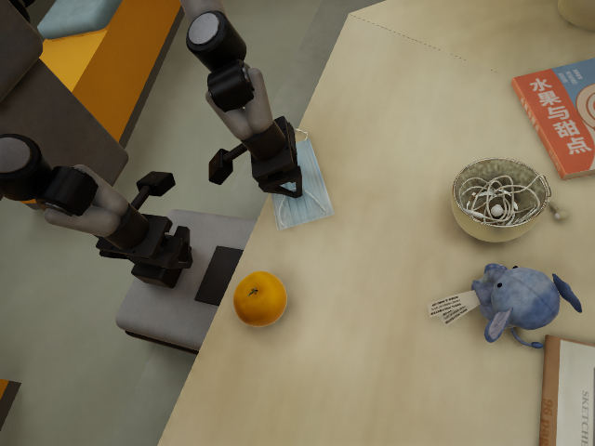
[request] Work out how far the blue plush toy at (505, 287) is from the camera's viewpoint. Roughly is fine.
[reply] From the viewpoint of this photo, the blue plush toy at (505, 287) is 0.42 m away.
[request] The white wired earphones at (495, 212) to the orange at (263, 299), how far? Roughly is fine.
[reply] The distance from the white wired earphones at (495, 212) to the orange at (263, 299) is 0.34 m.
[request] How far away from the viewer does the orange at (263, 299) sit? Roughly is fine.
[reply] From the viewpoint of this photo, the orange at (263, 299) is 0.51 m away.
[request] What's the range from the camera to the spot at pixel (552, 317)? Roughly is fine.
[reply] The depth of the spot at pixel (552, 317) is 0.41 m.
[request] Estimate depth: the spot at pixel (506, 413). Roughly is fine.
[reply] Looking through the camera, the spot at pixel (506, 413) is about 0.43 m away.
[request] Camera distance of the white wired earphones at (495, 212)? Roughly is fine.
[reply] Seen from the camera, the white wired earphones at (495, 212) lies at a depth of 0.53 m.
